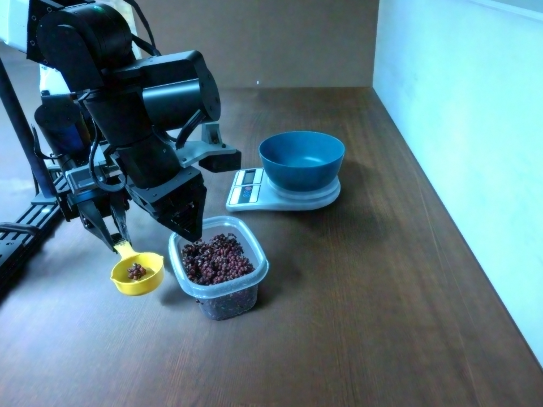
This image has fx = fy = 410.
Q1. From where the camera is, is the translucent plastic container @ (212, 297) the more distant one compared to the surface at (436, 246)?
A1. nope

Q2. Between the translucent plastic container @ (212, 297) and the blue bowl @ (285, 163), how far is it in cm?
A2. 42.1 centimetres

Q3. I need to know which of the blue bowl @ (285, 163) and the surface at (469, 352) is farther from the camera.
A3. the blue bowl @ (285, 163)

